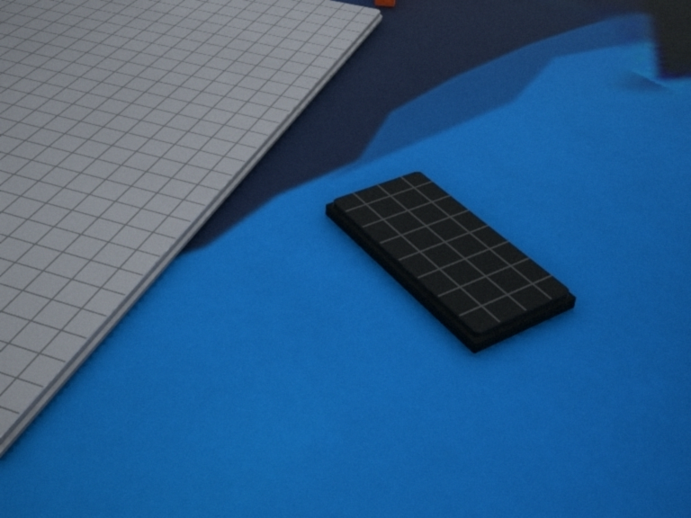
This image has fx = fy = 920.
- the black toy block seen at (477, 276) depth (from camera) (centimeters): 22.4
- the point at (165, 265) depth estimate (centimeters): 22.8
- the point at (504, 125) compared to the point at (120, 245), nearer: point at (120, 245)
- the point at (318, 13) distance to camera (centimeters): 34.6
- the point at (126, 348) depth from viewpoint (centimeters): 20.8
